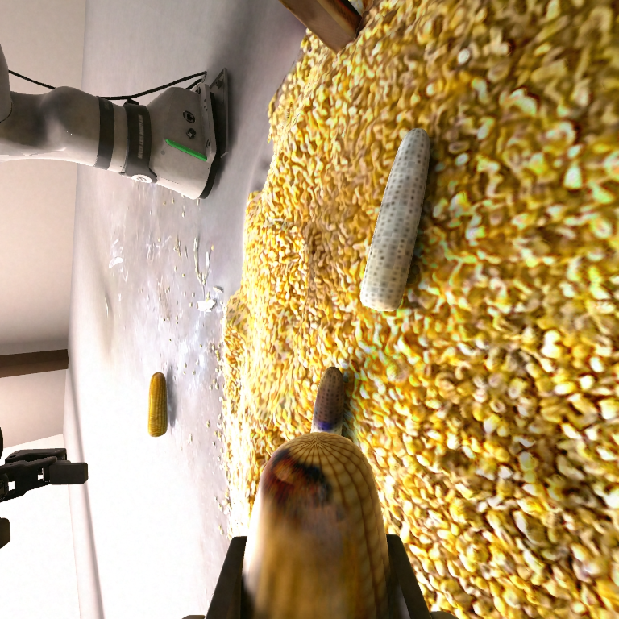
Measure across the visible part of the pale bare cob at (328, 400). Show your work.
Actual size ≈ 2.7 cm
Opposite edges: (316, 399), (343, 402)
Size in pixels = √((343 - 316)² + (402 - 399)²) = 27 px
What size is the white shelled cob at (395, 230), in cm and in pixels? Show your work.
Actual size ≈ 13.5 cm
Opposite edges: (378, 310), (418, 128)
Size in pixels = √((418 - 378)² + (310 - 128)²) = 186 px
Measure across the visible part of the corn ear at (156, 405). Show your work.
Actual size ≈ 19.3 cm
Opposite edges: (156, 372), (156, 437)
Size in pixels = 437 - 372 = 65 px
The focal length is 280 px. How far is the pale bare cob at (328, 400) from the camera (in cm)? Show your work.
Depth = focal length × actual size / size in pixels = 280 × 2.7 / 27 = 28.0 cm
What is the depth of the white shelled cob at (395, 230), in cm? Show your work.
Depth = focal length × actual size / size in pixels = 280 × 13.5 / 186 = 20.3 cm
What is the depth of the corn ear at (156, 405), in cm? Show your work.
Depth = focal length × actual size / size in pixels = 280 × 19.3 / 65 = 83.1 cm
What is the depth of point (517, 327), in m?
0.192
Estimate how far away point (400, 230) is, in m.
0.208
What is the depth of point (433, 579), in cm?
23.4
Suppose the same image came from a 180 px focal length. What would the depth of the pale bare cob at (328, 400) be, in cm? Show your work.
Depth = focal length × actual size / size in pixels = 180 × 2.7 / 27 = 18.0 cm
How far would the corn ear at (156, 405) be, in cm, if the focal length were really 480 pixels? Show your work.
Depth = focal length × actual size / size in pixels = 480 × 19.3 / 65 = 142.5 cm
